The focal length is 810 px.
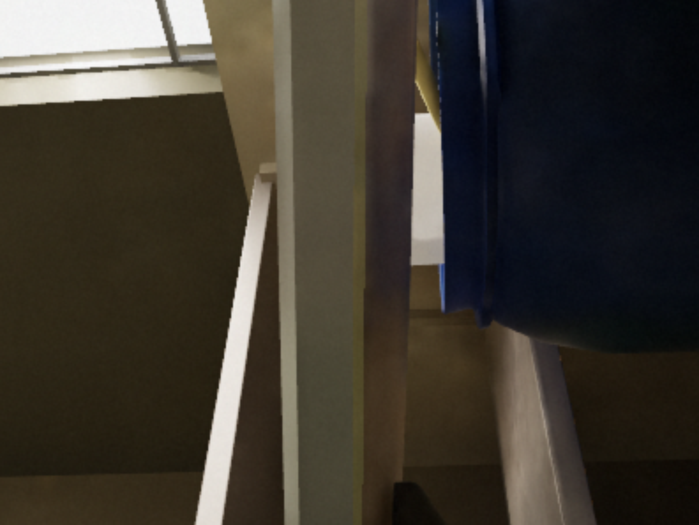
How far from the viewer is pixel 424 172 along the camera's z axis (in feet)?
2.887

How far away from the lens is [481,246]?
0.808m

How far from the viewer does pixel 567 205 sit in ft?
2.410

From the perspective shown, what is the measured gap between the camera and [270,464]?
1.345m

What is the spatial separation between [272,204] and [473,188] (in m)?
0.739

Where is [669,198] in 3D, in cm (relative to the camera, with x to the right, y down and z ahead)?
(27.9, -5.6, 71.0)

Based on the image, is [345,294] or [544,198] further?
[544,198]

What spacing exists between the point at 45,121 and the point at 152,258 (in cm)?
38.8

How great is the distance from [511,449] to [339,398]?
1.464 m

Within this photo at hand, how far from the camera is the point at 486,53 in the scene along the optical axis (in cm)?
72.6

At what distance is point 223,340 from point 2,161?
0.655m

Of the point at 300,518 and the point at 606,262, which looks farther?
the point at 606,262

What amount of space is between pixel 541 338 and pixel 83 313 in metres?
1.278

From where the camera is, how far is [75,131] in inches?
59.25

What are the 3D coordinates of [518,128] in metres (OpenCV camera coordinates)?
(0.152, -0.121, 0.733)

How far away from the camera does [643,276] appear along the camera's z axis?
2.483 feet

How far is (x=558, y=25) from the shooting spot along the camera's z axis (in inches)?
27.93

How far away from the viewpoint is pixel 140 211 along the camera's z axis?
5.408 feet

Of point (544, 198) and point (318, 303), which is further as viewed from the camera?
point (544, 198)

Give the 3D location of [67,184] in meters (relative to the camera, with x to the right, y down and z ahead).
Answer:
(-0.557, -0.154, 1.600)

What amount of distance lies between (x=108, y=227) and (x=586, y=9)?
121.7 cm
